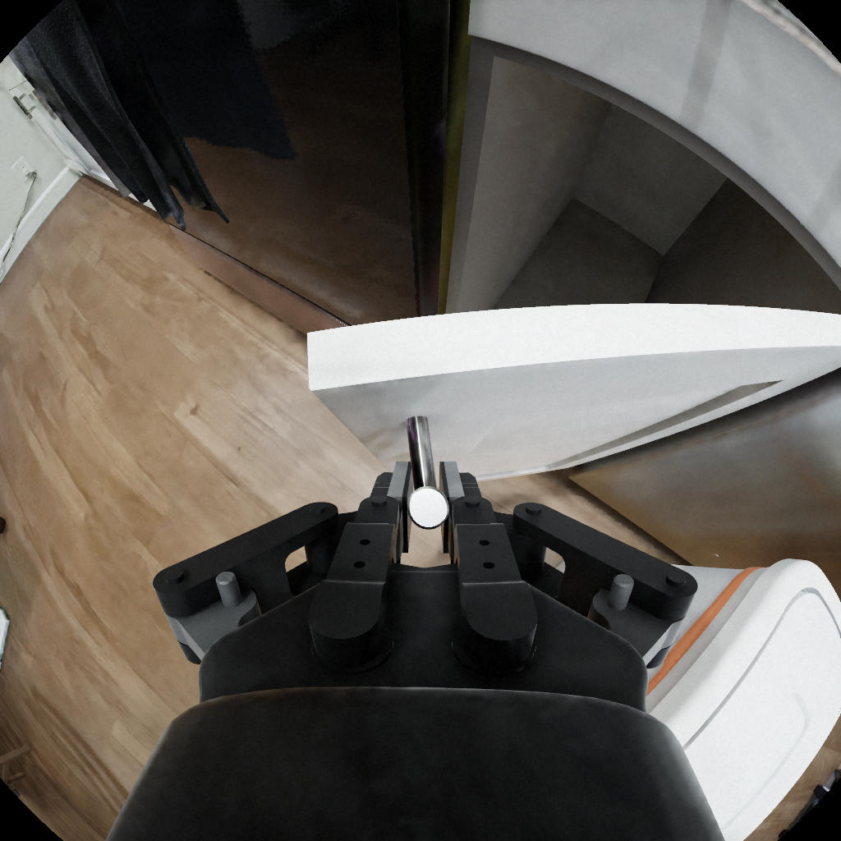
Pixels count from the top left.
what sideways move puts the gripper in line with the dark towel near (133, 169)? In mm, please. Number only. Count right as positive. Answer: -311
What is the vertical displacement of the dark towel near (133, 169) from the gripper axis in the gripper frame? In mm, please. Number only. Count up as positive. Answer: +260
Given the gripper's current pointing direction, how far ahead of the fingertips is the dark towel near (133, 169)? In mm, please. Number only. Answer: 168
